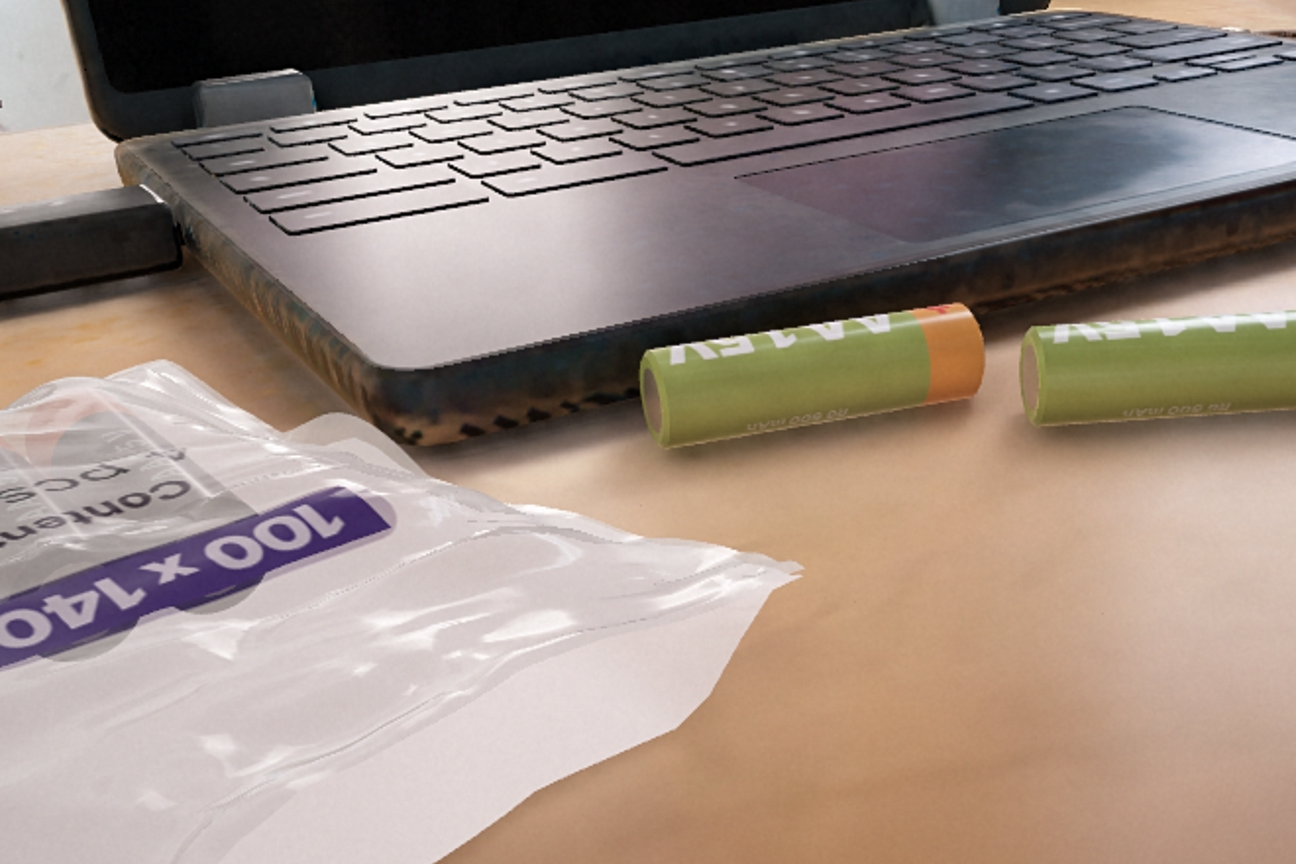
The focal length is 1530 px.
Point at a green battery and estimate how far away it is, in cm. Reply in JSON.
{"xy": [1132, 370], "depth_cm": 21.6}
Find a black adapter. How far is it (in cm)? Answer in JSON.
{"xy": [128, 218], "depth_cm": 29.9}
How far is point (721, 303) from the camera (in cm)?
23.6
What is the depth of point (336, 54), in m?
0.399
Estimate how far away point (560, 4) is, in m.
0.424
